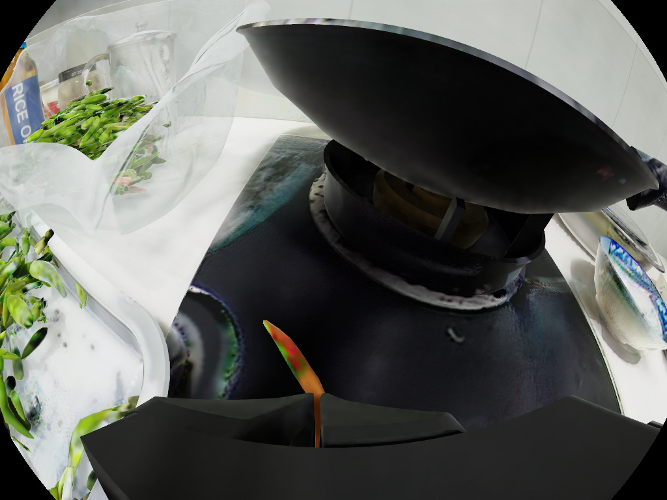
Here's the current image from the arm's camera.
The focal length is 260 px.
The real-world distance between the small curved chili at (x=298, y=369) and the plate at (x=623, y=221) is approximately 0.429 meters.
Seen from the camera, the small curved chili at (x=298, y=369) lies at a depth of 0.100 meters.
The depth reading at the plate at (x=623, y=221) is 0.187 meters.
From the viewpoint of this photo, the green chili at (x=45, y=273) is 0.074 meters away.
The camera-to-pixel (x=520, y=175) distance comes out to 0.068 meters.
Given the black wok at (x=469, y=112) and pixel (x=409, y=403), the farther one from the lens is pixel (x=409, y=403).
